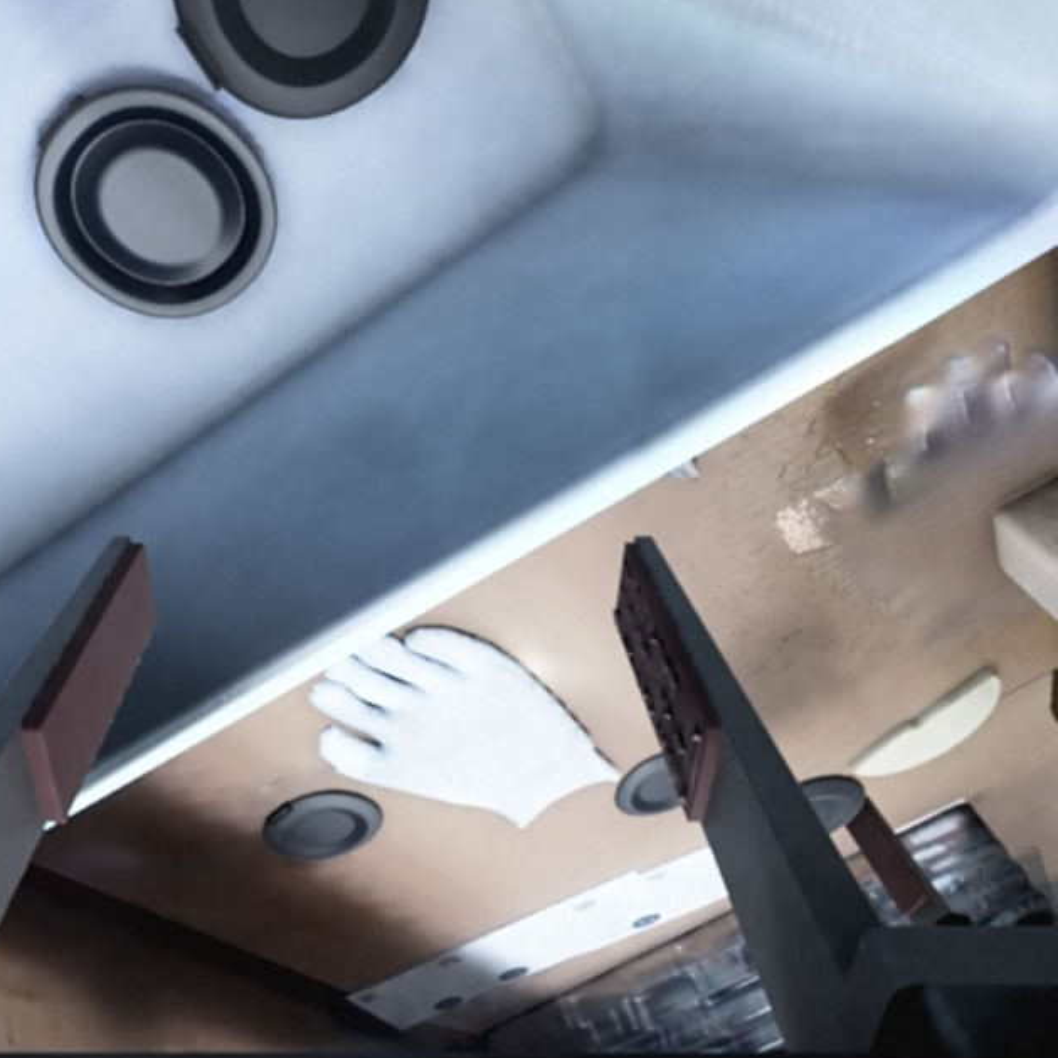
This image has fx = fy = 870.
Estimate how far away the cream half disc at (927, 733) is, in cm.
52.6
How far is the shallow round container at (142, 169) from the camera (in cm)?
25.8
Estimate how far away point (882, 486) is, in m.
0.409
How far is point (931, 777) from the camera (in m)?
0.610
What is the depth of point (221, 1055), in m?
0.078
